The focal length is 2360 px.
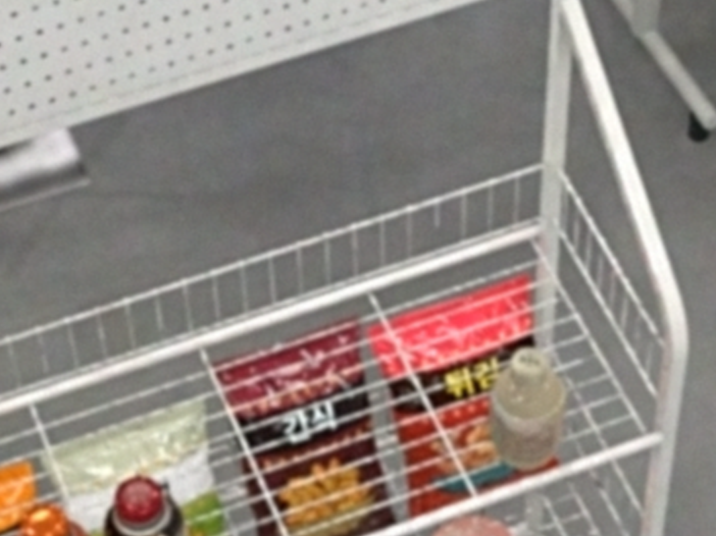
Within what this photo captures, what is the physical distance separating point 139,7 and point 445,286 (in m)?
1.499

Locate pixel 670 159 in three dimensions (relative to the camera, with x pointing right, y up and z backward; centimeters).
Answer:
(44.5, 15.4, -335.2)

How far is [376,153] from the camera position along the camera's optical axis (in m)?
3.370

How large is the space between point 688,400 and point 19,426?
34.62 inches

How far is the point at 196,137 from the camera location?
11.141ft

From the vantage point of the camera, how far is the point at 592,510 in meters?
3.001

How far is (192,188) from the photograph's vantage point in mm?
3338

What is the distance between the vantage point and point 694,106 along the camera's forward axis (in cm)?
332.4

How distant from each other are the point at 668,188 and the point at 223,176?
0.630 m

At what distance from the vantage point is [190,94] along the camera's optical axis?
3446 mm

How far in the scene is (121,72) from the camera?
1.813 meters

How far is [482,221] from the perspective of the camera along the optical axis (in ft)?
10.799

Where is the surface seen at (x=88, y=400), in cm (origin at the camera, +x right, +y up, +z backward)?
(-35.5, -17.5, -312.3)

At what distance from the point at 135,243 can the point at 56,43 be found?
1.525m

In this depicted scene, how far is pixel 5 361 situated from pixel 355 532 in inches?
39.82

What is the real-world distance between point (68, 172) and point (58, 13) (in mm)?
1632

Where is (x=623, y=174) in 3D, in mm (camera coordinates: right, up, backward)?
(218, 77, -1932)

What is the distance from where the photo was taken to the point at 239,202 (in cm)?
332.1
